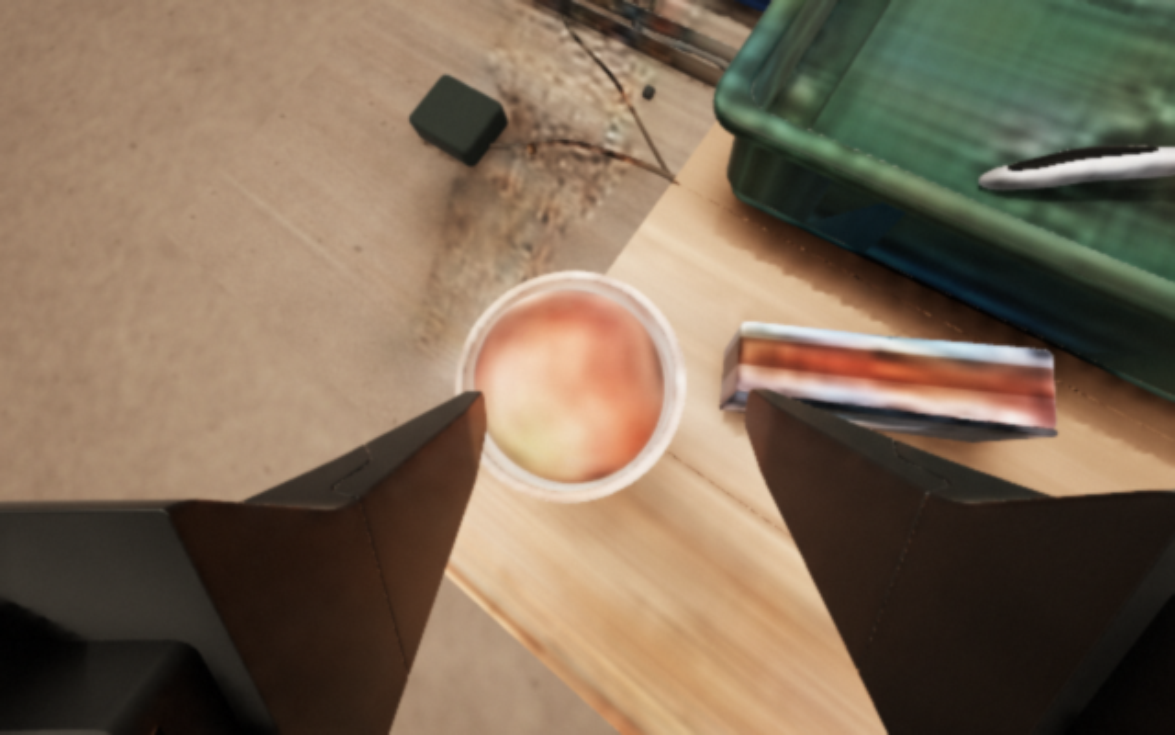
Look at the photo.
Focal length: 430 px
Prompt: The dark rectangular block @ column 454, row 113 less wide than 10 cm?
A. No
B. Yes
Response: A.

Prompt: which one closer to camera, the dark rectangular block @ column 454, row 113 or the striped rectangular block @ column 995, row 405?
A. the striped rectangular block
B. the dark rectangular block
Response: A.

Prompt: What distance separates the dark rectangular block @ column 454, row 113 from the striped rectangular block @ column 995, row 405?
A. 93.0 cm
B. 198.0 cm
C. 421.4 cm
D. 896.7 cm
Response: A.

